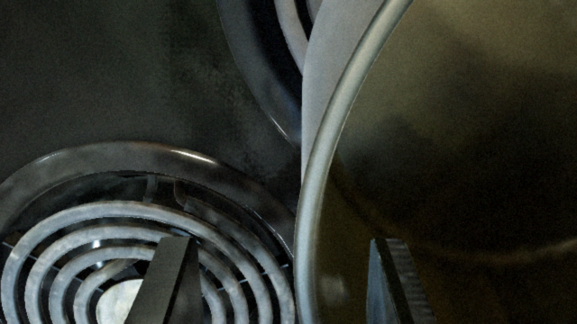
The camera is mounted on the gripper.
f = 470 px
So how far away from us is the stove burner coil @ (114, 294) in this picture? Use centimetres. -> About 23.5 centimetres.
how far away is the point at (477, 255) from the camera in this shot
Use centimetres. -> About 21.6 centimetres.
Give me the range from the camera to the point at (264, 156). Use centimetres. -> About 21.4 centimetres.
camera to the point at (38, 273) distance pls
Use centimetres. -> About 22.8 centimetres.
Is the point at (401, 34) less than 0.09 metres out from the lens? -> No.
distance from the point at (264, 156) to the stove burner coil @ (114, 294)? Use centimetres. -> About 10.4 centimetres.
